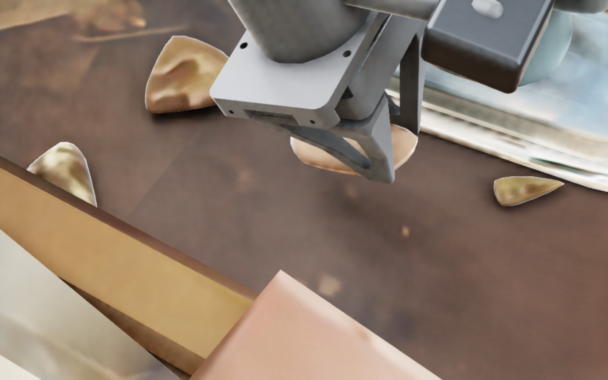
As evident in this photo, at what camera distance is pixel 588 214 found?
2.066ft

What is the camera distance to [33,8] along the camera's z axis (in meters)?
0.748

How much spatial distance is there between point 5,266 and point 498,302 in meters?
0.244

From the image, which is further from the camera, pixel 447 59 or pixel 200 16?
pixel 200 16

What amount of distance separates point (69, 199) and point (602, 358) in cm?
27.8

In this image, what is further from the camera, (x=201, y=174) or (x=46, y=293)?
(x=201, y=174)

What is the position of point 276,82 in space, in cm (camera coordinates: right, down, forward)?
(-1.2, -4.7, 51.4)

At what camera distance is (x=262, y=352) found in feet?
1.480

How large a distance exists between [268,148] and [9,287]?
190 millimetres

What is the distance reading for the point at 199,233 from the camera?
0.641 metres

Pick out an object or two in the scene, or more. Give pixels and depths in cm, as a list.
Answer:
- small brown triangular fragment (191, 80): 68.8 cm
- wood chip (534, 186): 63.2 cm

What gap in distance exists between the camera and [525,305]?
601 mm

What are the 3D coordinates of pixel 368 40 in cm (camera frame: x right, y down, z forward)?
(2.8, -6.4, 51.1)

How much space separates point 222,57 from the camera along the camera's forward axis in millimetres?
698

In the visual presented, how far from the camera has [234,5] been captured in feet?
1.648

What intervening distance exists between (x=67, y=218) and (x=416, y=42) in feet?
0.601

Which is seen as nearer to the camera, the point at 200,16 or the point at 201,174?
the point at 201,174

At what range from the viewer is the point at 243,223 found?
643 millimetres
